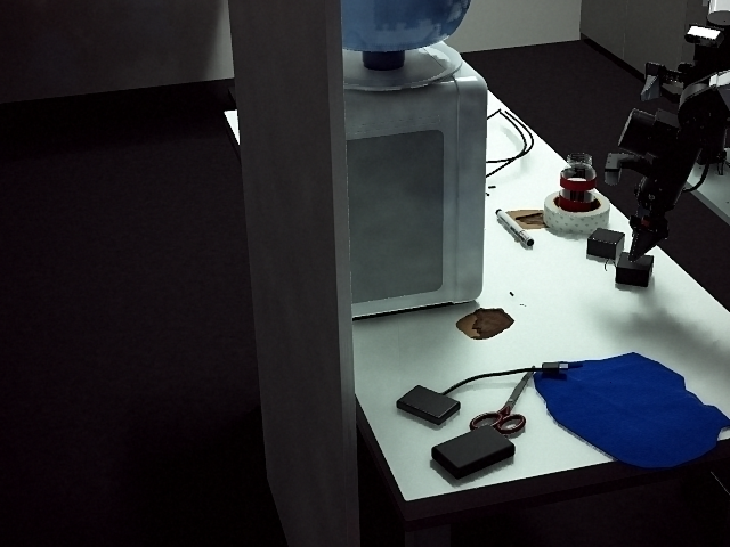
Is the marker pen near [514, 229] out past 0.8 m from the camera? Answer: yes
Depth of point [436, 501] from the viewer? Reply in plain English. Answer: Approximately 1.44 m.
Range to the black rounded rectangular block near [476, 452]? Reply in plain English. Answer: Looks like 1.47 m.
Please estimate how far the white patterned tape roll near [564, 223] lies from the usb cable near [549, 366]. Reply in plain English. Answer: That's roughly 0.47 m.
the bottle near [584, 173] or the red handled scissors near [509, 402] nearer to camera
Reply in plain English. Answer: It looks like the red handled scissors is nearer.
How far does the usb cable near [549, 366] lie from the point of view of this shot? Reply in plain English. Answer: Estimated at 1.63 m.
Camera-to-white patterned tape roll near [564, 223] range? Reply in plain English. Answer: I'd say 2.04 m.
